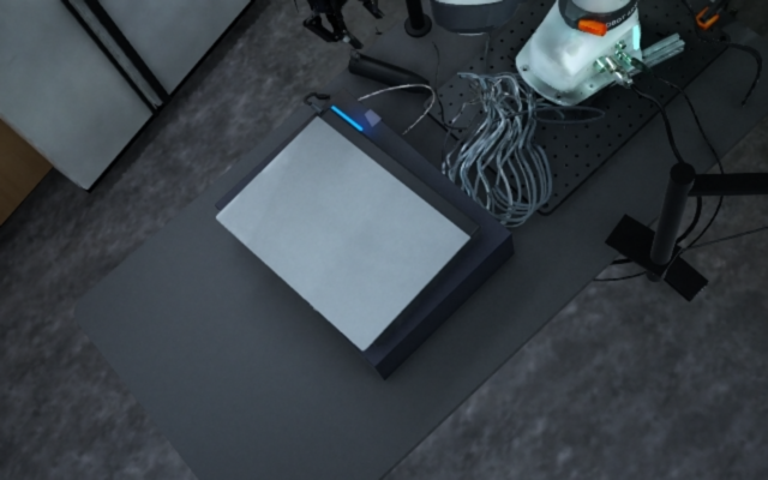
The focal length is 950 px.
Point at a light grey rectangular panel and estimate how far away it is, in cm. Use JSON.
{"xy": [402, 245], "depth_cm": 145.9}
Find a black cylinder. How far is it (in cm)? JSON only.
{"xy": [363, 70], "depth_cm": 171.0}
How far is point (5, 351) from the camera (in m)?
2.77
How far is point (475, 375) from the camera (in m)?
1.50
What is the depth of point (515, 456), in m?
2.41
